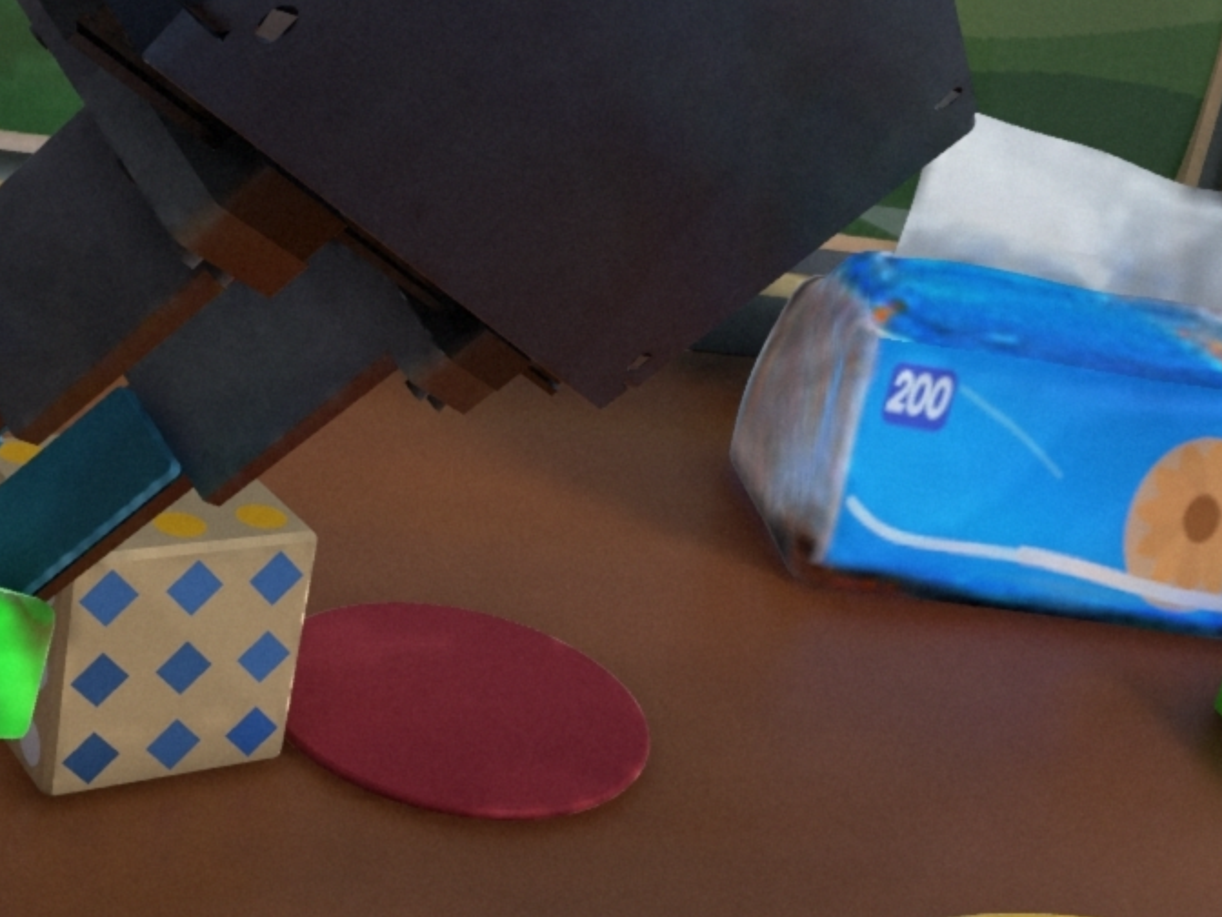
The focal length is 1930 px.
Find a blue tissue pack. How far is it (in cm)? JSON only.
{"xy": [1162, 490], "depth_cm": 53.9}
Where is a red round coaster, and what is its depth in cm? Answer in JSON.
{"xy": [504, 708], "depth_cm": 44.4}
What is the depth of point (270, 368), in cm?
27.7
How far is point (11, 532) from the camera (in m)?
0.287
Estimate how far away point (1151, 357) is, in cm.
53.6
